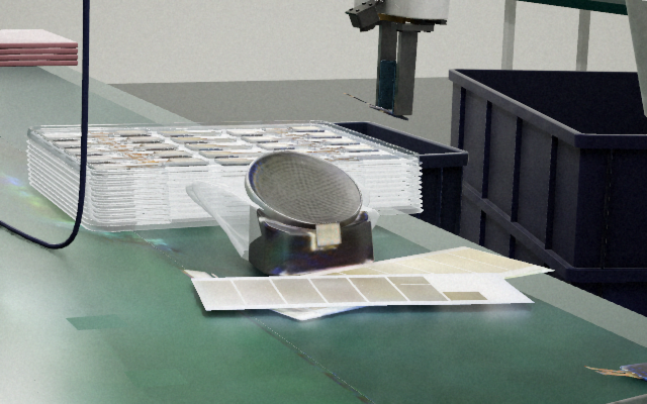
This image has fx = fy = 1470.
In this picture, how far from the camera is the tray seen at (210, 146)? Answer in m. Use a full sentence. In camera coordinates, the tray seen at (210, 146) has a depth of 1.68 m.
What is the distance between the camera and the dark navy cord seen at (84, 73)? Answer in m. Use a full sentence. Measured from the camera, the dark navy cord seen at (84, 73) is 1.33 m away.
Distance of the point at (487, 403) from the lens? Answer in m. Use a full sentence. The photo places the point at (487, 403) at a depth of 1.02 m.
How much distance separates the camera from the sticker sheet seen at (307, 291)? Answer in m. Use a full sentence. Judging by eye, the sticker sheet seen at (307, 291) is 1.27 m from the camera.
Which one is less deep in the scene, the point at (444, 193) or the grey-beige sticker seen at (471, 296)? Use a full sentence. Measured from the camera, the closer of the point at (444, 193) and the grey-beige sticker seen at (471, 296) is the grey-beige sticker seen at (471, 296).
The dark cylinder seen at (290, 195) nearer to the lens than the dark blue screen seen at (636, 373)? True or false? False.
